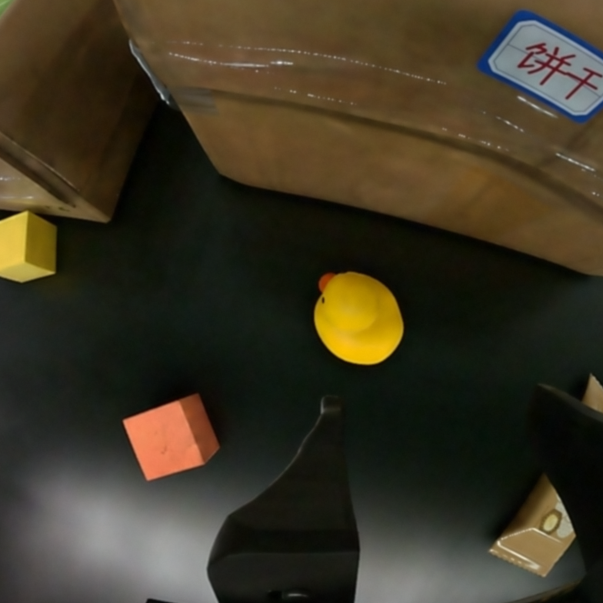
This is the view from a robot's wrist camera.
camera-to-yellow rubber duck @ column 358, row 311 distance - 0.167 m.
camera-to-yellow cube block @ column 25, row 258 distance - 0.182 m.
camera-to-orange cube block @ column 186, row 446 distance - 0.167 m.
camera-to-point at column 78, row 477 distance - 0.196 m.
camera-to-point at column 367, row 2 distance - 0.067 m.
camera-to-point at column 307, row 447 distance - 0.081 m.
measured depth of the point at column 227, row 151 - 0.178 m.
